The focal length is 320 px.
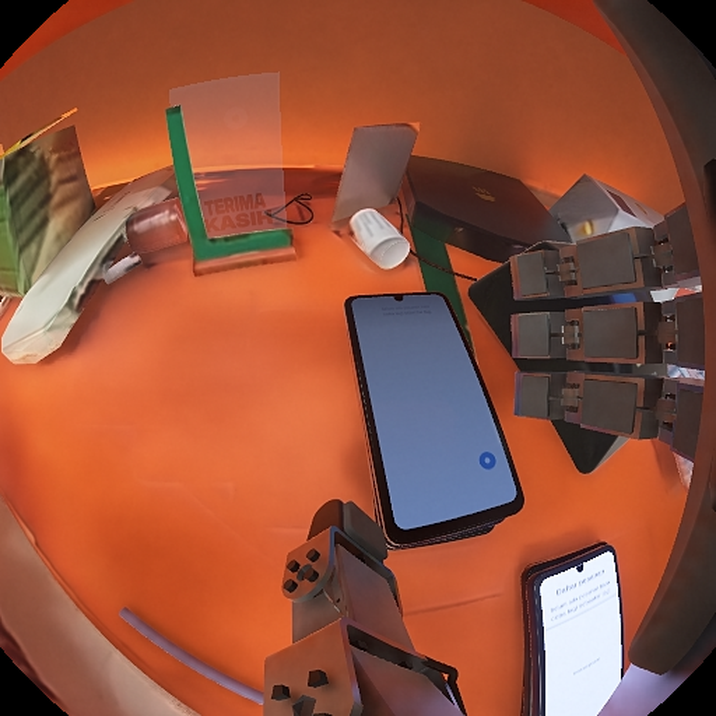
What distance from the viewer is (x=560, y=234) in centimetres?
34.8

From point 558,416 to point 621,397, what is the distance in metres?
0.043

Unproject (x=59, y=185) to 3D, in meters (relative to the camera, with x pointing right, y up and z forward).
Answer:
(-0.374, 0.216, 0.227)

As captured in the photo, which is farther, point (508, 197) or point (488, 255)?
point (508, 197)

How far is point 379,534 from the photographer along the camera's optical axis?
10.6cm

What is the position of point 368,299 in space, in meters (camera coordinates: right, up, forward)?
(0.008, 0.042, 0.228)

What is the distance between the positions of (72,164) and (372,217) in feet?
1.342

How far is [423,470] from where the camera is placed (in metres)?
0.158

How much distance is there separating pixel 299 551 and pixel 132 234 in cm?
34.7

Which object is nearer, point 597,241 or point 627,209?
point 597,241

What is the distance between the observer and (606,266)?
0.348 feet

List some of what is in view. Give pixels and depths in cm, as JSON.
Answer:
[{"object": "clear acrylic sign", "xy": [223, 204], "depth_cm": 25.3}, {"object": "thin gray upright panel", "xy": [374, 153], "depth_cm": 28.4}]

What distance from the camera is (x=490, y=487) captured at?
6.03 inches

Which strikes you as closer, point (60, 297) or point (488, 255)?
point (60, 297)

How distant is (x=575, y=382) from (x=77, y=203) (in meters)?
0.608

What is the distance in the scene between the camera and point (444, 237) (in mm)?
340

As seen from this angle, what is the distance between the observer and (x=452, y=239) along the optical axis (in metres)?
0.338

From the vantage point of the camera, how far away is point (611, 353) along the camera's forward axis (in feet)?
0.359
